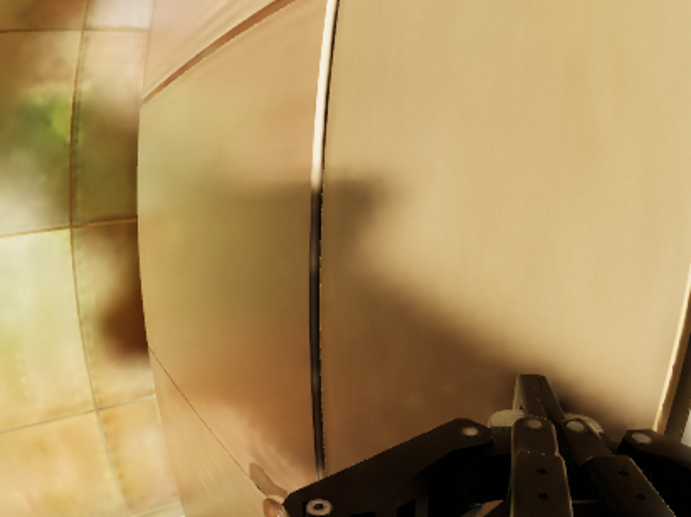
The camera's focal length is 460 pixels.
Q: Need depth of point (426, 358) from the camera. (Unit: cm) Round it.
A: 20 cm
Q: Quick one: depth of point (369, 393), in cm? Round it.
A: 24 cm
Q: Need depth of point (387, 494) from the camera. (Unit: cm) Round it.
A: 8 cm
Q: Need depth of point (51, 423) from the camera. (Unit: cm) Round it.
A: 76 cm
